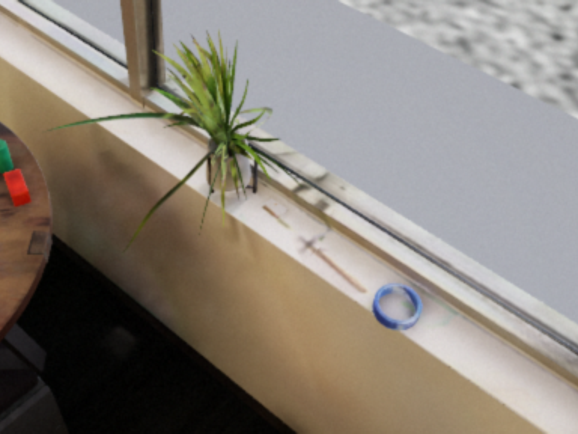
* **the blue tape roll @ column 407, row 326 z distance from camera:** 1.30 metres
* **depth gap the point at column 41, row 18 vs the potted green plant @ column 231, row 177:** 0.39 metres
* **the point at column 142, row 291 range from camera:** 2.10 metres
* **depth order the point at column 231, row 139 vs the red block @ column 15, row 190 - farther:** the point at column 231, row 139
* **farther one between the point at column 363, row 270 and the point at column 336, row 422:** the point at column 336, row 422
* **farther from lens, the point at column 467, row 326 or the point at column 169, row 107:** the point at column 169, row 107
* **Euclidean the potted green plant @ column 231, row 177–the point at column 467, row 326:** 0.57 metres
